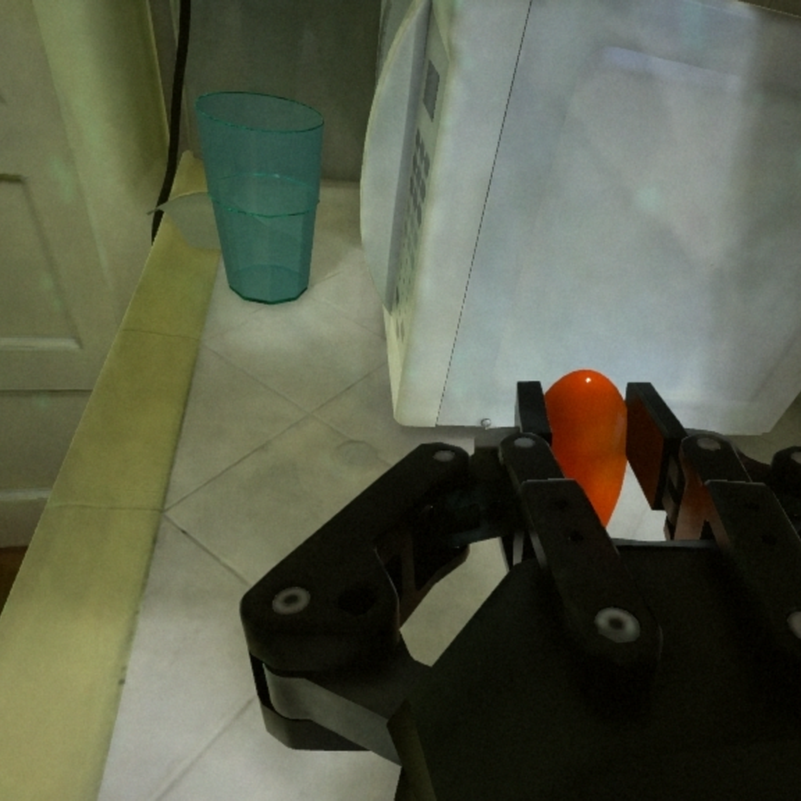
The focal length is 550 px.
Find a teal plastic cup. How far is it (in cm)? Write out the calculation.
Location: (262, 192)
Endpoints: (258, 93), (258, 302)
Apparent span = 302 - 93 = 209 px
Actual span: about 15.8 cm
Distance from the camera = focal length * actual span / apparent span = 550 * 15.8 / 209 = 41.6 cm
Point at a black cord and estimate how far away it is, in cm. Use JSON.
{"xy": [182, 4], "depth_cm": 45.8}
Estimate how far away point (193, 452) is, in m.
0.329
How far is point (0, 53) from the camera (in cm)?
63.2
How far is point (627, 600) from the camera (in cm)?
7.6
